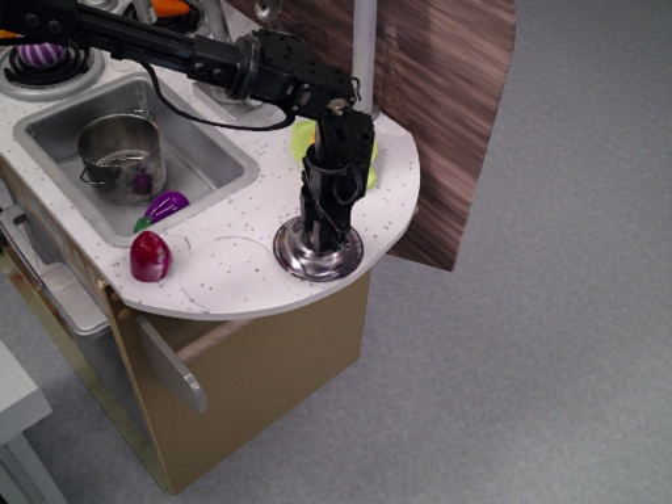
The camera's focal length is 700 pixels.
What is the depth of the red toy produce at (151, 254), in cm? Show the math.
Real size ~ 5.0 cm
Opposite edges: (151, 231), (151, 282)
Apparent size = 282 - 231 = 51 px
Distance from the camera = focal length * real size / apparent size = 700 * 5.0 / 51 = 68.6 cm
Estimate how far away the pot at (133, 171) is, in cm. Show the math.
Real size ~ 11.2 cm
Opposite edges: (113, 114), (127, 205)
Apparent size = sqrt((127 - 113)**2 + (205 - 114)**2) = 92 px
Distance from the camera = focal length * real size / apparent size = 700 * 11.2 / 92 = 85.2 cm
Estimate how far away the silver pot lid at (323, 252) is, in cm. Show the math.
Real size ~ 9.0 cm
Opposite edges: (273, 242), (362, 260)
Apparent size = sqrt((362 - 273)**2 + (260 - 242)**2) = 91 px
Distance from the camera = focal length * real size / apparent size = 700 * 9.0 / 91 = 69.2 cm
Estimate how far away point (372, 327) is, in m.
1.294
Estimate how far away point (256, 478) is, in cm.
109.7
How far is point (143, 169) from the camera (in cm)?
78.8
